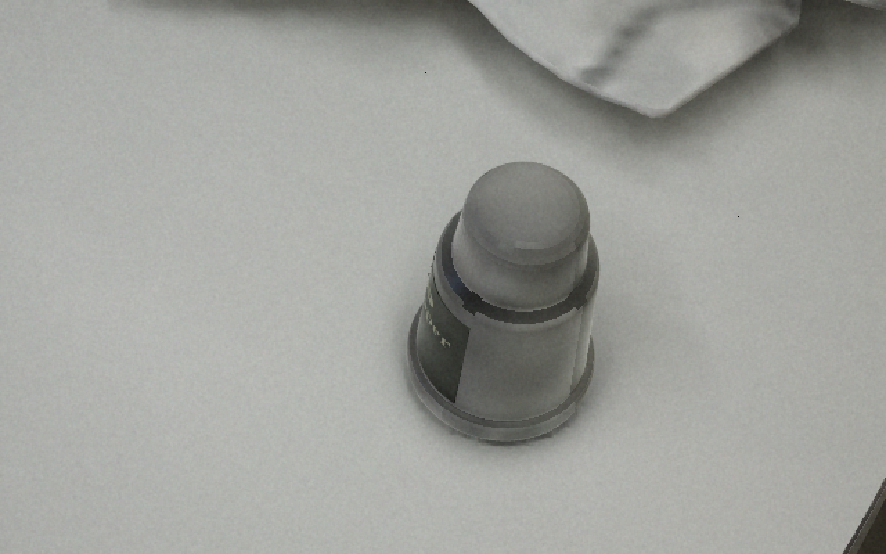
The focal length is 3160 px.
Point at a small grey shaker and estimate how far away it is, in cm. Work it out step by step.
Position in the image: (494, 353)
Edges: (416, 313), (593, 347)
Size in pixels = √((593 − 416)² + (347 − 313)²) = 180 px
Physical size ≈ 4.5 cm
Depth = focal length × physical size / size in pixels = 3160 × 4.5 / 180 = 79.0 cm
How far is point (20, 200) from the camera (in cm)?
78.4
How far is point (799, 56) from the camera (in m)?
0.828
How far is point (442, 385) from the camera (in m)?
0.750
